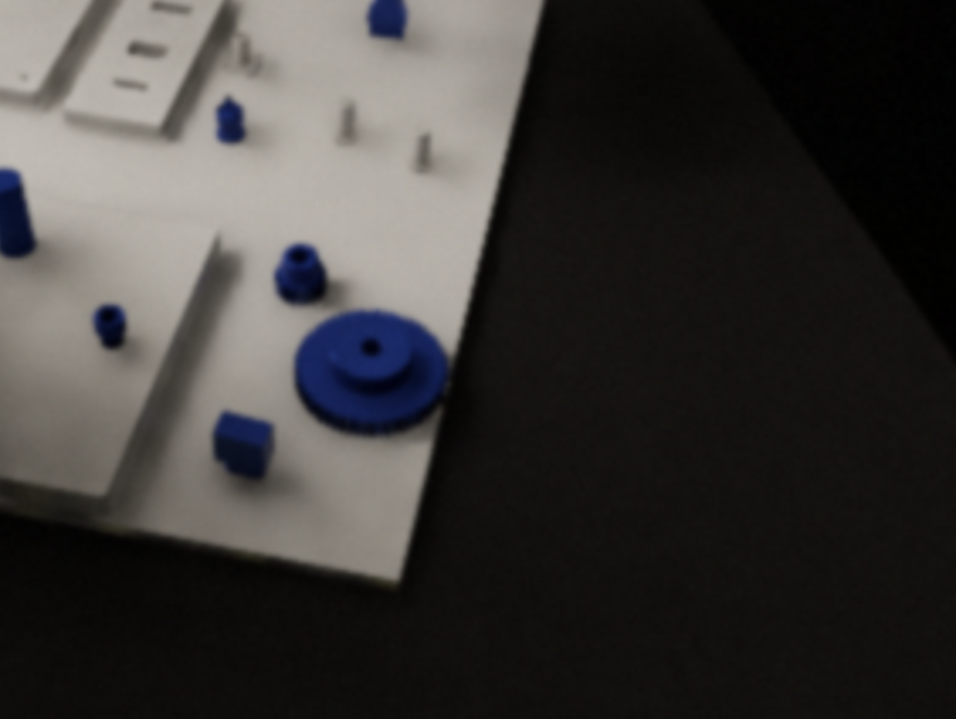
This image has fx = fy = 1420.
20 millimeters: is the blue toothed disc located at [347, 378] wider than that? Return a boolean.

True

